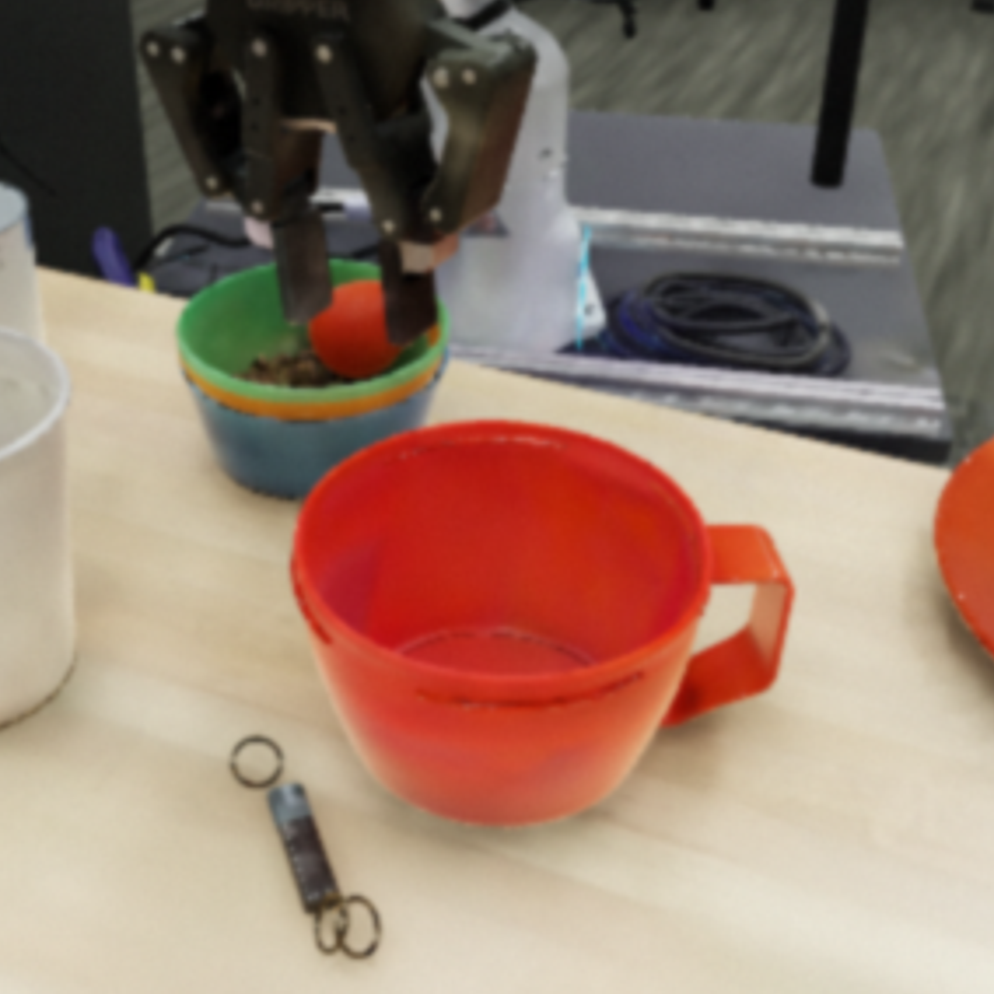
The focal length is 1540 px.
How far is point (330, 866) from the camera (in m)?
0.480
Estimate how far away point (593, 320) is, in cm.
118.3
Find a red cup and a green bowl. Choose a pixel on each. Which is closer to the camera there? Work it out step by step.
Red cup: pixel (428, 617), depth: about 58.1 cm
Green bowl: pixel (215, 313), depth: about 70.1 cm
Depths: 58.1 < 70.1
Answer: red cup
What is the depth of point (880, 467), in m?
0.688
